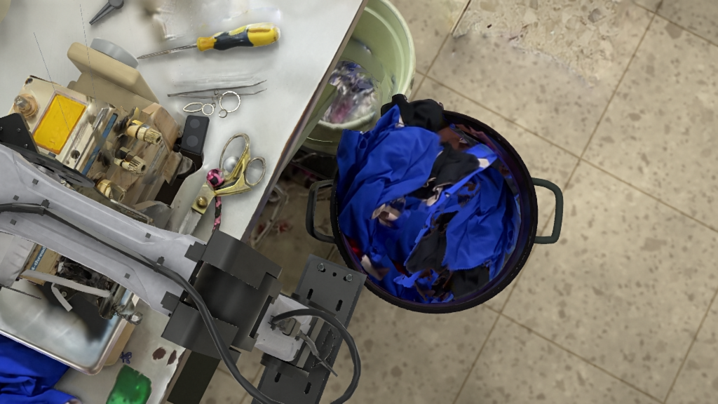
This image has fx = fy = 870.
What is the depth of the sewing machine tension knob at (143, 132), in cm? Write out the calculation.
True size: about 3.8 cm
Endpoints: (128, 125), (160, 140)
Apparent size = sqrt((160 - 128)^2 + (140 - 125)^2) = 35 px
Depth = focal length * true size / apparent size = 870 * 3.8 / 35 = 94.5 cm
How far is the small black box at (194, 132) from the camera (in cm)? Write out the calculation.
True size: about 5.1 cm
Endpoints: (190, 152), (198, 115)
Apparent size = sqrt((198 - 190)^2 + (152 - 115)^2) = 38 px
Depth = focal length * true size / apparent size = 870 * 5.1 / 38 = 116.8 cm
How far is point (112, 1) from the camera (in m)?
1.174
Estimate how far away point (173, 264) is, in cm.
65.2
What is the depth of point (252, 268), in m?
0.691
